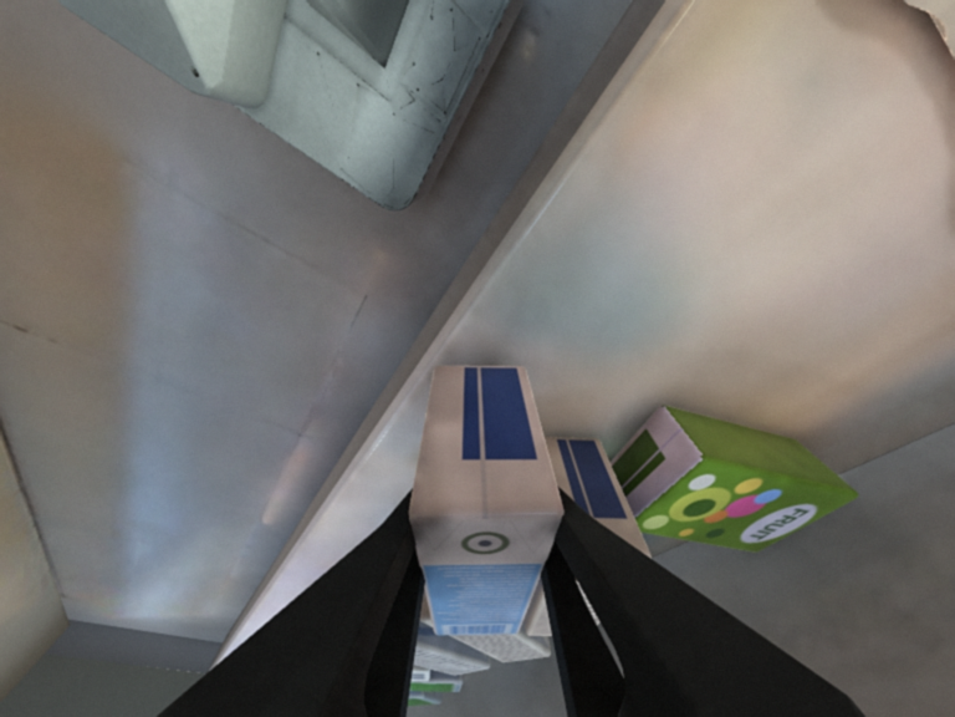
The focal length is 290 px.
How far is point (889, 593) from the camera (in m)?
0.15
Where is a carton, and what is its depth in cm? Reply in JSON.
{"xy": [470, 544], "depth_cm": 7.6}
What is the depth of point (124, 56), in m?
0.63
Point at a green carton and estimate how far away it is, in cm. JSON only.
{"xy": [711, 484], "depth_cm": 13.3}
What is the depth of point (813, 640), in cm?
16.4
